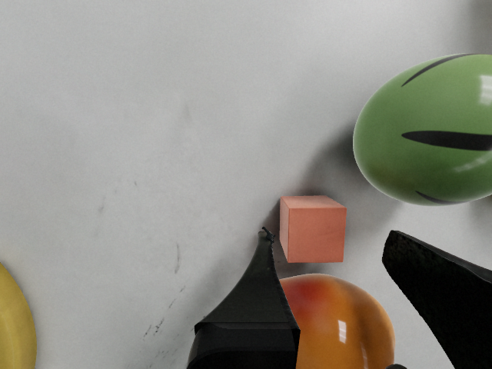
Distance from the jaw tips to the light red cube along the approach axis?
1.2 cm
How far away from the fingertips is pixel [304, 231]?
1.5 cm
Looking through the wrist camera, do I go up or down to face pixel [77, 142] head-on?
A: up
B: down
A
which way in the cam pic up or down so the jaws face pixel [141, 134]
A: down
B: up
B
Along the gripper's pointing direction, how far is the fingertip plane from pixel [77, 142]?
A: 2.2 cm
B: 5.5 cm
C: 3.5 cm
B
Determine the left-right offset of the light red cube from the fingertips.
Left by 0.5 cm
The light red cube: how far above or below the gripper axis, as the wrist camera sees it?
Up by 0.4 cm
